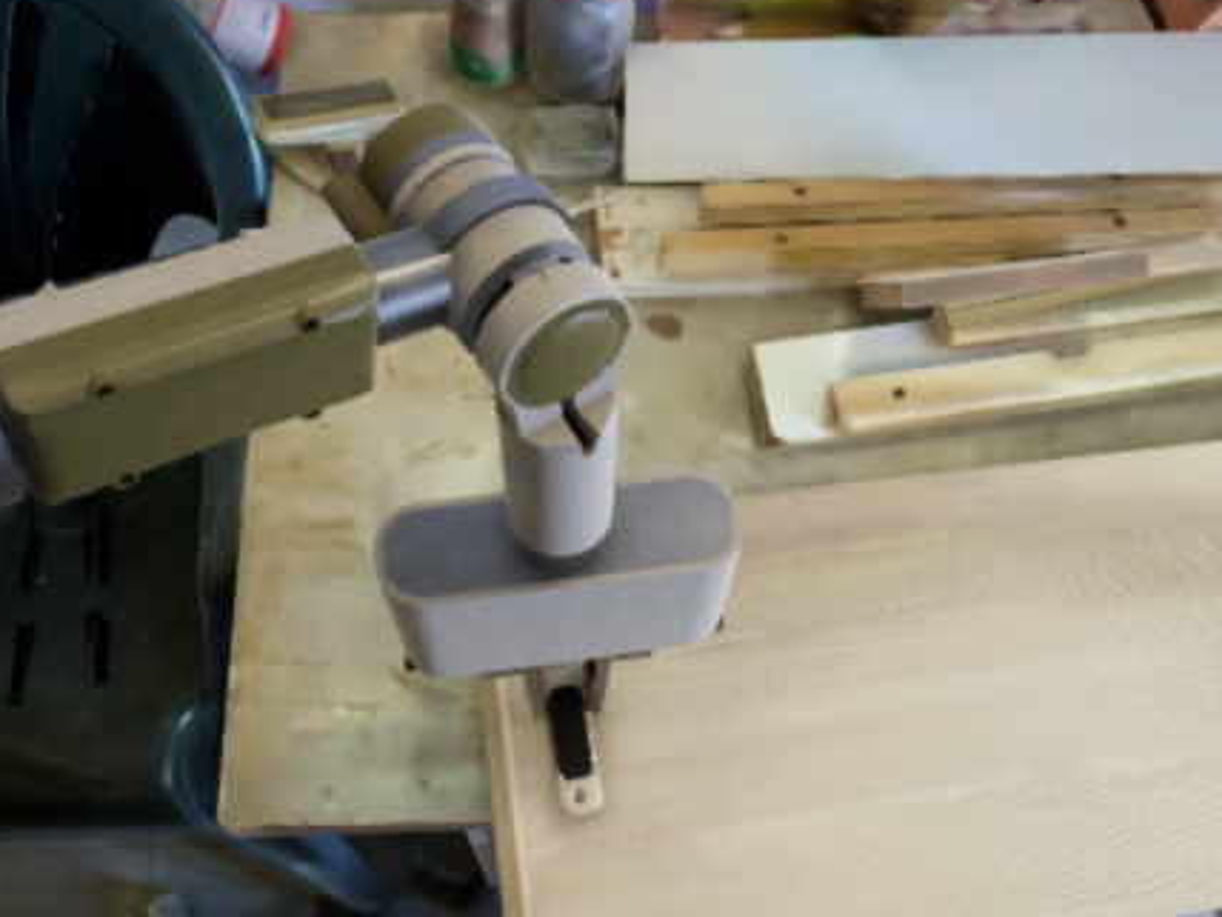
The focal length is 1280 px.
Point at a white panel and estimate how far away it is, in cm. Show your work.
Location: (1000, 115)
Endpoints: (948, 37), (950, 177)
Size in the image = √((950 - 948)² + (177 - 37)²) = 140 px
Actual size ≈ 9.5 cm
Depth = focal length × actual size / size in the image = 1280 × 9.5 / 140 = 86.9 cm
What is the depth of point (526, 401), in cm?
41.7
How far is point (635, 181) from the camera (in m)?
0.839
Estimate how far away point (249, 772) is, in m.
0.699
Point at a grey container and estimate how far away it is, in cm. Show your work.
Location: (586, 32)
Endpoints: (528, 27), (633, 27)
Size in the image = 633 - 528 = 105 px
Actual size ≈ 6.8 cm
Depth = focal length × actual size / size in the image = 1280 × 6.8 / 105 = 82.9 cm
